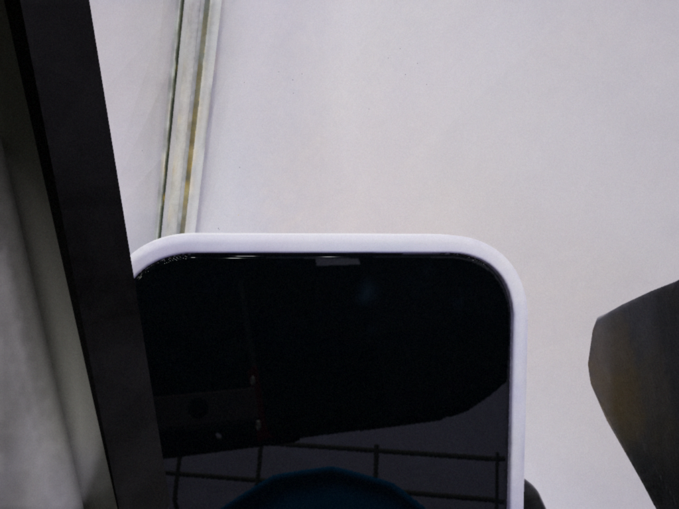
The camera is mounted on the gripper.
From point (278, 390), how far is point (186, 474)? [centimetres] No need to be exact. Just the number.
2

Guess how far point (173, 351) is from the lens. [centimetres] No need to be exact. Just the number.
13

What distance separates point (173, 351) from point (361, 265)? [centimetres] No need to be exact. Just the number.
3

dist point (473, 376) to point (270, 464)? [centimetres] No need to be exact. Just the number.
4

